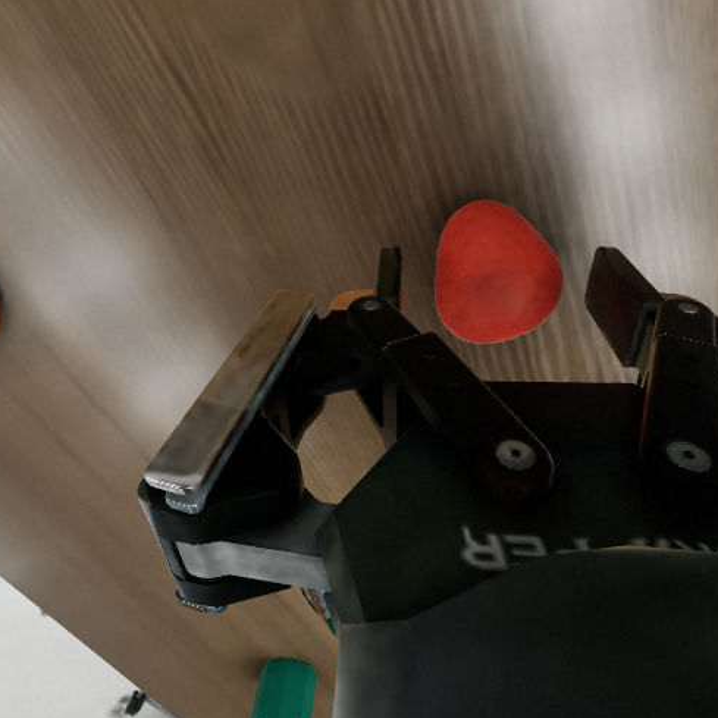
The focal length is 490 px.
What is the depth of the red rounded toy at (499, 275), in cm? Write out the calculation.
Real size ≈ 4.3 cm
Edges: (499, 202), (499, 341)
Size in pixels = 341 - 202 = 139 px
Distance = focal length · real size / size in pixels = 490 · 4.3 / 139 = 15.2 cm
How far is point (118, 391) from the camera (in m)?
0.226
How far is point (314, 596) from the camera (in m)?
0.279
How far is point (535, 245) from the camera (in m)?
0.148
